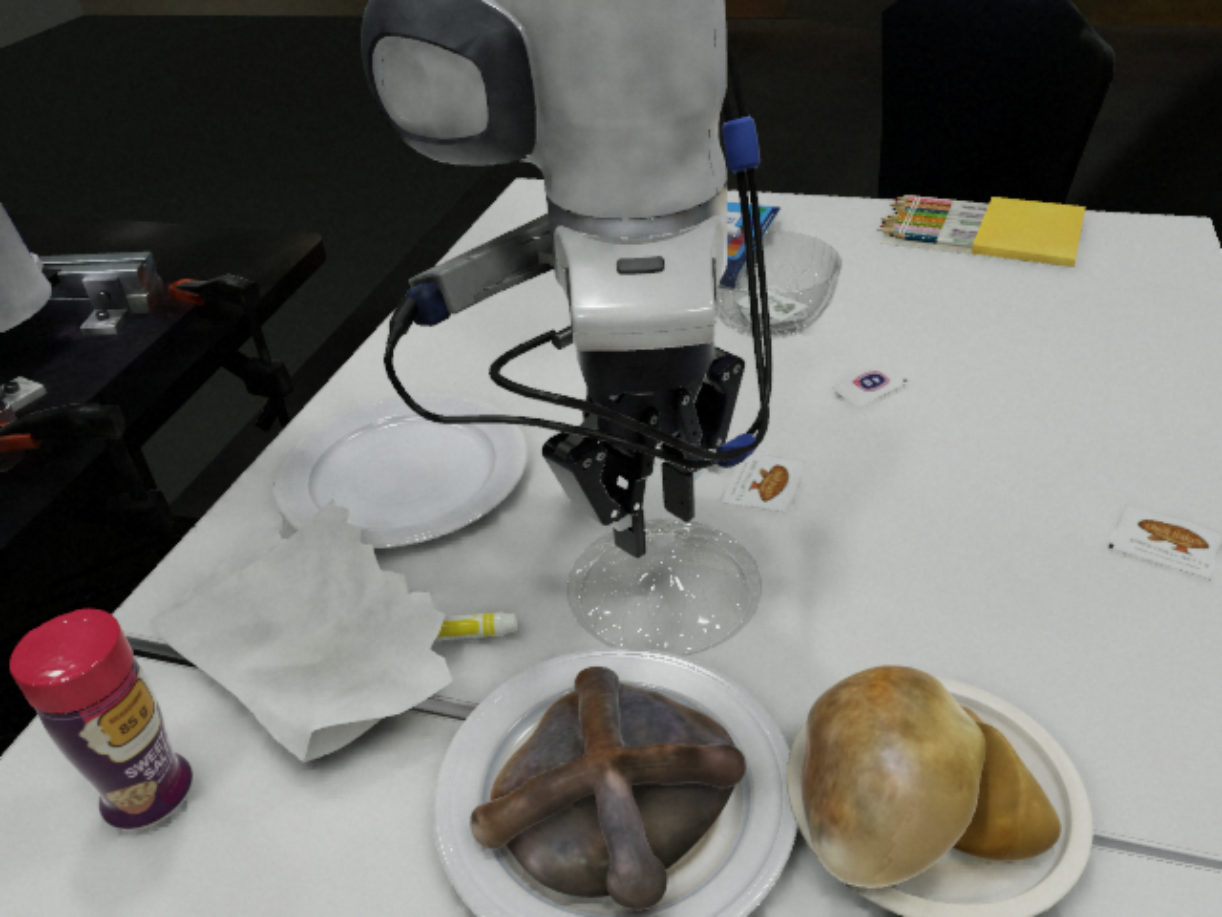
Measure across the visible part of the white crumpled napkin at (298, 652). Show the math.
Actual size ≈ 11.5 cm
Endpoints: (241, 700), (394, 573)
Size in pixels = √((394 − 241)² + (700 − 573)²) = 199 px
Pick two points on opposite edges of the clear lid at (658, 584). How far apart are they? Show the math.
Actual size ≈ 12.4 cm
Endpoints: (569, 573), (759, 598)
Size in pixels = √((759 − 569)² + (598 − 573)²) = 192 px
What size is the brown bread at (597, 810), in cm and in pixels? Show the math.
Actual size ≈ 11.7 cm
Endpoints: (546, 886), (673, 699)
Size in pixels = √((673 − 546)² + (886 − 699)²) = 226 px
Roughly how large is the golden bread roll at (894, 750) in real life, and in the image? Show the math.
Actual size ≈ 10.2 cm
Endpoints: (880, 886), (903, 666)
Size in pixels = √((903 − 880)² + (886 − 666)²) = 221 px
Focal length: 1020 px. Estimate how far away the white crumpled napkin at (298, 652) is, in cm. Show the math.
Distance = focal length × actual size / size in pixels = 1020 × 11.5 / 199 = 58.9 cm
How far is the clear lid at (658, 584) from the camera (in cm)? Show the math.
Distance = focal length × actual size / size in pixels = 1020 × 12.4 / 192 = 65.9 cm
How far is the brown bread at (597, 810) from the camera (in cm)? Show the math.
Distance = focal length × actual size / size in pixels = 1020 × 11.7 / 226 = 52.8 cm
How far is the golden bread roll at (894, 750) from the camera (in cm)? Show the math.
Distance = focal length × actual size / size in pixels = 1020 × 10.2 / 221 = 47.1 cm
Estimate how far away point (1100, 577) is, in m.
0.644
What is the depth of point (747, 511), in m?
0.718
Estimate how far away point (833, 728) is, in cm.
49.1
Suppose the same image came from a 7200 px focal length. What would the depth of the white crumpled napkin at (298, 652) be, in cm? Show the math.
Distance = focal length × actual size / size in pixels = 7200 × 11.5 / 199 = 416.1 cm
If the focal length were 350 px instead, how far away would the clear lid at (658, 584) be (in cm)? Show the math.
Distance = focal length × actual size / size in pixels = 350 × 12.4 / 192 = 22.6 cm
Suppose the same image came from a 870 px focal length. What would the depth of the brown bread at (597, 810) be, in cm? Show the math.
Distance = focal length × actual size / size in pixels = 870 × 11.7 / 226 = 45.0 cm
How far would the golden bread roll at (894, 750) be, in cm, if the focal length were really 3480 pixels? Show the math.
Distance = focal length × actual size / size in pixels = 3480 × 10.2 / 221 = 160.6 cm
